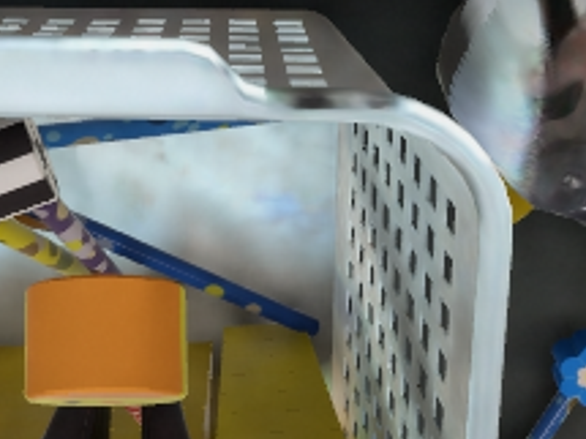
[request] Give me the range from the camera to the white basket @ [287, 194].
[reply] around 41.0 centimeters
[request] closer to camera: the spot at pixel [508, 113] or the spot at pixel [55, 377]?
[reply] the spot at pixel [55, 377]
[request] How far apart, point to point, are the spot at pixel [55, 377] and the white basket @ [287, 194]?
[reply] around 27.6 centimeters
[request] how far away is the spot at pixel [470, 118] from the camera in this shot
[reply] around 35.1 centimeters
[request] How far does the camera sit from the spot at pixel [143, 14]?
[reply] around 37.5 centimeters
[request] Judging by depth only, is the spot at pixel [140, 9] nearer to the viewer than the spot at pixel [500, 271]? (Y/N)
[reply] N
